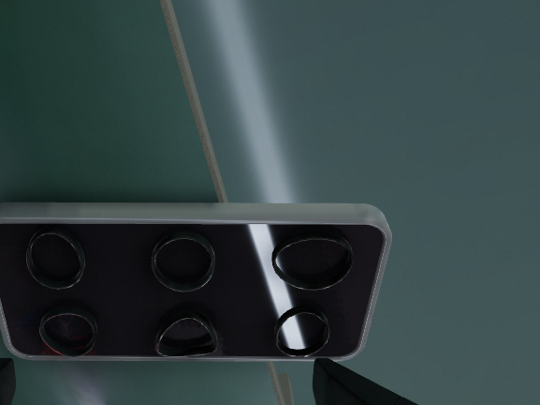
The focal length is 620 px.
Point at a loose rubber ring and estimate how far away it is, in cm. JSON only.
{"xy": [194, 237], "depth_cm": 23.2}
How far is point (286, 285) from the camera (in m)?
0.251
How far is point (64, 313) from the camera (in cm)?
25.6
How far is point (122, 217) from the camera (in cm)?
23.1
